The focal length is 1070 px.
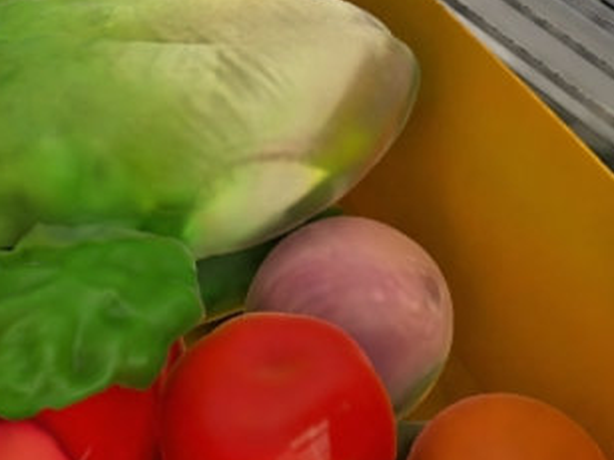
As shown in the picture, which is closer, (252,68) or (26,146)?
(26,146)

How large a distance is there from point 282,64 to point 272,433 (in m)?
0.11

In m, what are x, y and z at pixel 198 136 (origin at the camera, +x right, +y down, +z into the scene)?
(-0.031, -0.027, 0.304)

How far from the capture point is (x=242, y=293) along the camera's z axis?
14.48 inches

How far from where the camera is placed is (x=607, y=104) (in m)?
0.52

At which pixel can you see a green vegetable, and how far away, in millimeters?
(14,351), 273 millimeters

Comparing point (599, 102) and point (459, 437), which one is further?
point (599, 102)

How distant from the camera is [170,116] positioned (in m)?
0.30

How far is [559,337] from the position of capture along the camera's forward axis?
327 millimetres

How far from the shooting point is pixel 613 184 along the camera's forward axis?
29.6cm

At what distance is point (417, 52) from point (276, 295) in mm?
103

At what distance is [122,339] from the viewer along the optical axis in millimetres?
281

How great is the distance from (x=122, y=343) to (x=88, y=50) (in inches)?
3.42

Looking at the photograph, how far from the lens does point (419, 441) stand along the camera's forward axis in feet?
0.98

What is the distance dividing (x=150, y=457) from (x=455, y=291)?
0.13 metres

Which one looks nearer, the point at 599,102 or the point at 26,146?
the point at 26,146

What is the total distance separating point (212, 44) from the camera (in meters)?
0.32

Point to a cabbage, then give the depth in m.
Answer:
[156,84], 0.303 m

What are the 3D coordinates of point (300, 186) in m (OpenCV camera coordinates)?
(-0.002, -0.013, 0.325)
